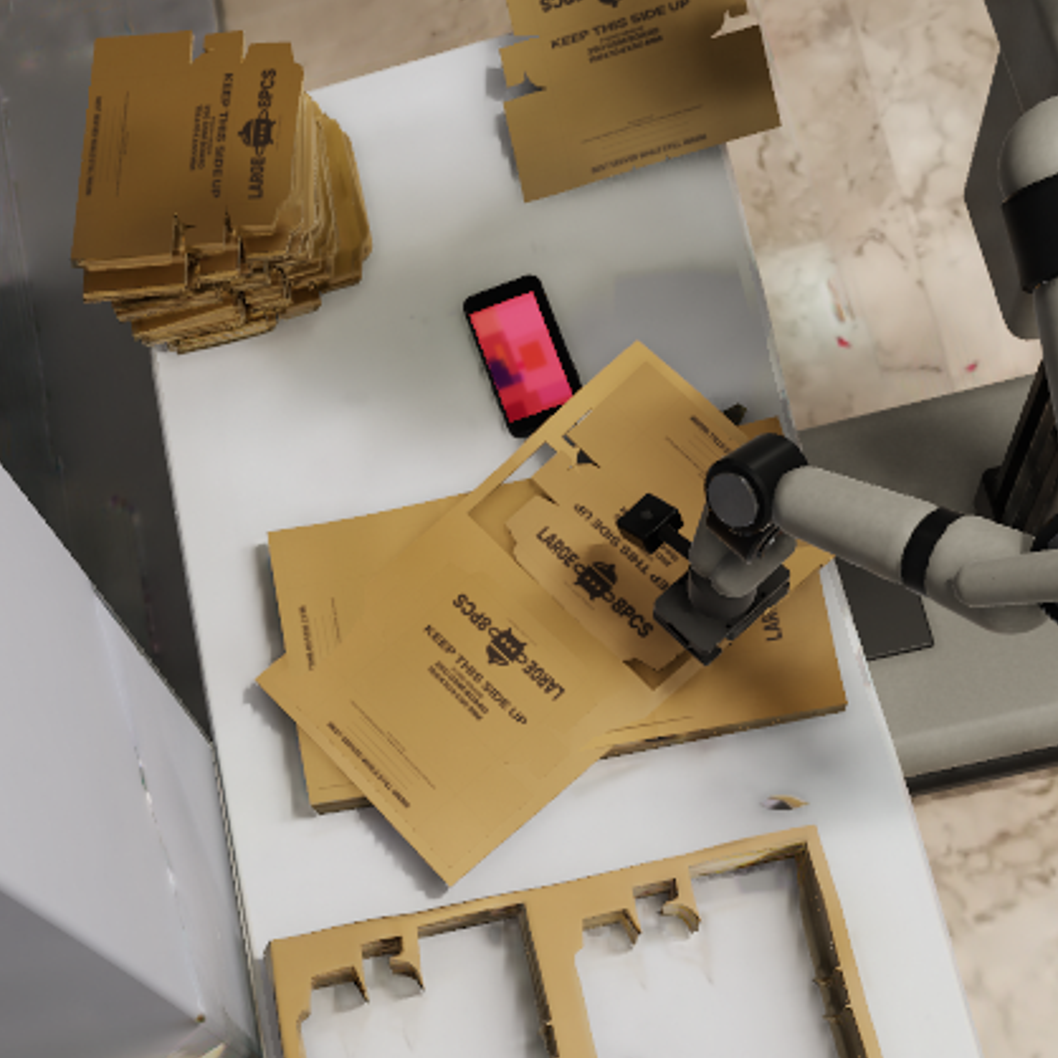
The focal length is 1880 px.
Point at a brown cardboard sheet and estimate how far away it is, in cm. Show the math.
Location: (434, 763)
Opposite edges: (362, 777), (531, 617)
Span in pixels = √((531 − 362)² + (777 − 617)²) = 233 px
Real span ≈ 21.9 cm
Distance = focal length × real span ÷ span in pixels = 1880 × 21.9 ÷ 233 = 176.7 cm
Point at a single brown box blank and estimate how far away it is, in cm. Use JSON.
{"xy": [628, 21], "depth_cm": 188.7}
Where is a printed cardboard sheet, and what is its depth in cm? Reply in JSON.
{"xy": [796, 649], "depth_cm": 170.3}
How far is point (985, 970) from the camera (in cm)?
234.5
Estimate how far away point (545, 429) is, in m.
1.81
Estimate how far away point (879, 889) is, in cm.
166.3
